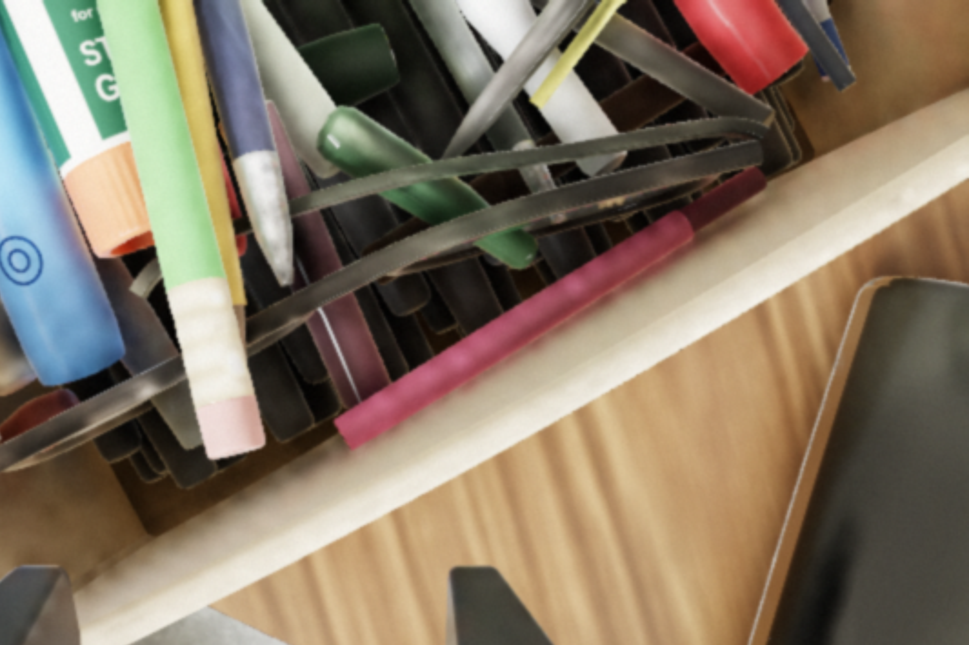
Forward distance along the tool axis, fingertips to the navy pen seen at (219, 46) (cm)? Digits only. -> 10.4
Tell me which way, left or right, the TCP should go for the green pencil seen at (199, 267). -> left
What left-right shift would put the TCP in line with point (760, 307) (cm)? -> right by 9.7
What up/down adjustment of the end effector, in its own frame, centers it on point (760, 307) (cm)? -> down by 4.7
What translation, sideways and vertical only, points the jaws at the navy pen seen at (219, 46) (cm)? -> left by 1.6 and up by 2.4
